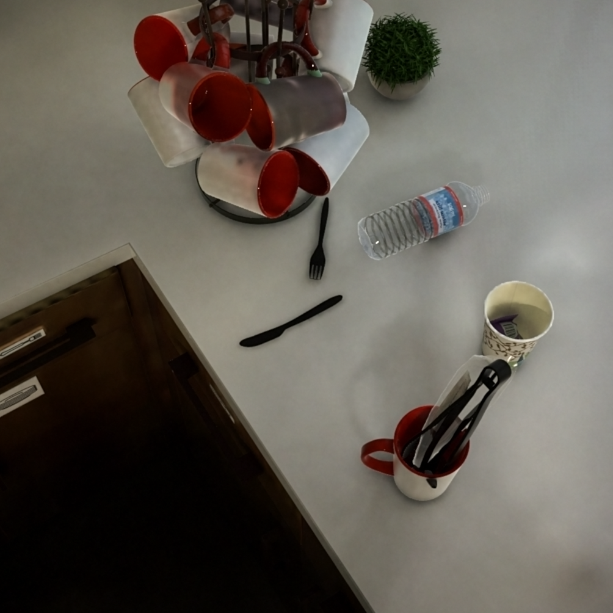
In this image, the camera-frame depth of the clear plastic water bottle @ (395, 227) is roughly 1.47 m.
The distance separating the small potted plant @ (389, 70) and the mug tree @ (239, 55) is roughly 0.37 m.
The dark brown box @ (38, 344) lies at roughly 1.51 m from the camera.
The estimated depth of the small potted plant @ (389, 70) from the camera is 1.52 m.
